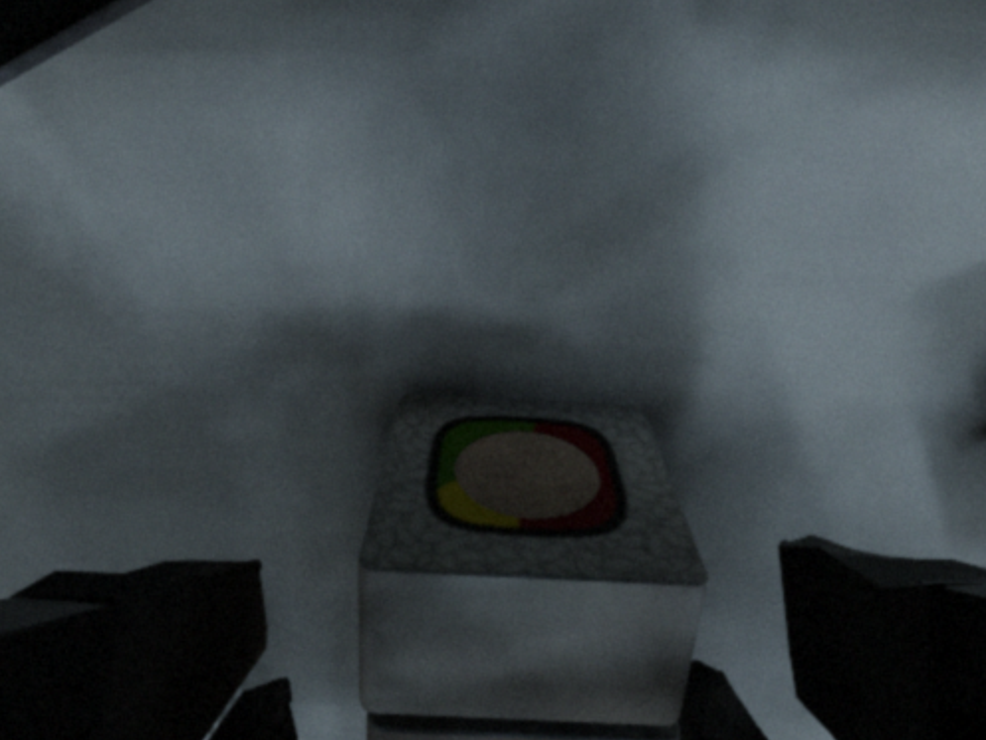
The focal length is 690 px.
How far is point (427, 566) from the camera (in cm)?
7.2
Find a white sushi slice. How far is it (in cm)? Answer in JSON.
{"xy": [469, 594], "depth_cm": 7.2}
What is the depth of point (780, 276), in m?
0.099
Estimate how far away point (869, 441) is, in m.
0.108
